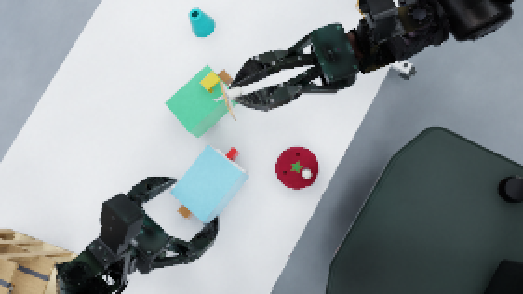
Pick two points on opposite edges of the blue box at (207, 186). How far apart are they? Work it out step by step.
Physical size ≈ 14.1 cm
Edge pixels: (184, 217), (236, 150)
Apparent size = √((236 − 184)² + (217 − 150)²) = 85 px
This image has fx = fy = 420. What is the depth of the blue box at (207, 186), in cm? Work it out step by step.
Depth = focal length × physical size ÷ apparent size = 420 × 14.1 ÷ 85 = 69.7 cm
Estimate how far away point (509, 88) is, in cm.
144.1
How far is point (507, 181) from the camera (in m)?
1.059
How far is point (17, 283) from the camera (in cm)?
69.5
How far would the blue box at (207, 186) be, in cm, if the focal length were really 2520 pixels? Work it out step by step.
Depth = focal length × physical size ÷ apparent size = 2520 × 14.1 ÷ 85 = 418.0 cm
